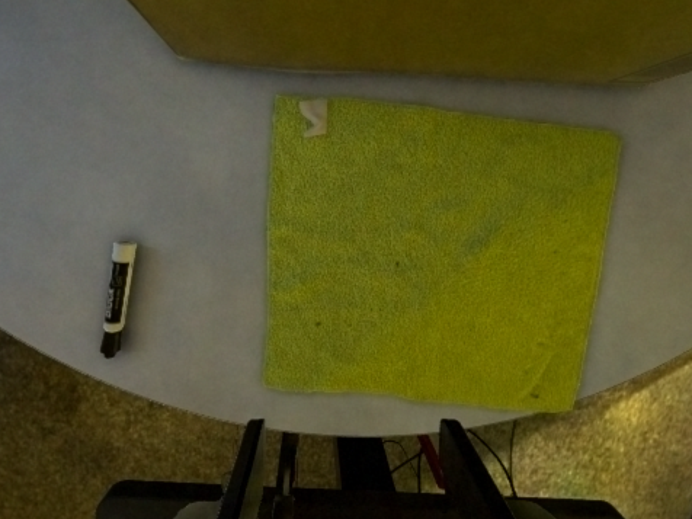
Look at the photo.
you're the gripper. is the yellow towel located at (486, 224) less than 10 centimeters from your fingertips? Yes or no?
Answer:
no
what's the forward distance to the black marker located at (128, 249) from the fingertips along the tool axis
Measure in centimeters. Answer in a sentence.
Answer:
The along-axis distance from the fingertips to the black marker located at (128, 249) works out to 16.3 centimeters.
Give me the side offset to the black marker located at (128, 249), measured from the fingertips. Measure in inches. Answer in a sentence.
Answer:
Laterally, the black marker located at (128, 249) lies away from the gripper tips by 7.9 inches to the left.
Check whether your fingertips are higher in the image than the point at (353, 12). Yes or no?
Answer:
No.
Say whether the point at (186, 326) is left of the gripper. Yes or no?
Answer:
yes
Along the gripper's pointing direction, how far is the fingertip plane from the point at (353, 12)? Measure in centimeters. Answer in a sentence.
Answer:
In the gripper's forward direction, the gap from the tips to the point at (353, 12) measures 9.9 centimeters.
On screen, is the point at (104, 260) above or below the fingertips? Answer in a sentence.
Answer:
In the shot, the point at (104, 260) is above the fingertips.
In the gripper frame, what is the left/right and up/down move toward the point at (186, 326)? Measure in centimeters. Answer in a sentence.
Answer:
To line the gripper up with the point at (186, 326) in its own frame, it should move 15.7 centimeters to the left and 5.0 centimeters down.
